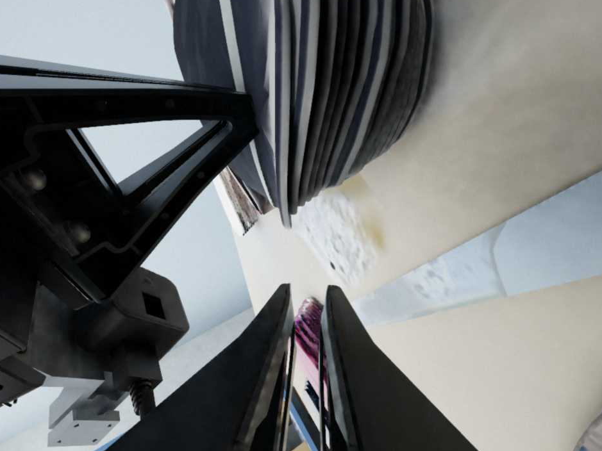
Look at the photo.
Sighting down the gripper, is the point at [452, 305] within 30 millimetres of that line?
no

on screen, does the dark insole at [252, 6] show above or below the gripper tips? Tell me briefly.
The dark insole at [252, 6] appears above the gripper tips in the camera image.

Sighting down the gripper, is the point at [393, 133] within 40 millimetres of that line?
no

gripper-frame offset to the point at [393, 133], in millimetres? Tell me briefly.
Shift 29 millimetres right, 47 millimetres up and 34 millimetres forward.

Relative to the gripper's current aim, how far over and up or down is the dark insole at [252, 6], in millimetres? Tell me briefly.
16 millimetres left and 82 millimetres up.

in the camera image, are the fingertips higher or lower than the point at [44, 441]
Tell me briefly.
The fingertips are higher in the camera image.

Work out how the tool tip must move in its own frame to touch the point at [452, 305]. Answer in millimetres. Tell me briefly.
Shift 68 millimetres right, 35 millimetres down and 33 millimetres forward.

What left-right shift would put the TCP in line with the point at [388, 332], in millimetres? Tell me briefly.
Roughly 55 millimetres right.

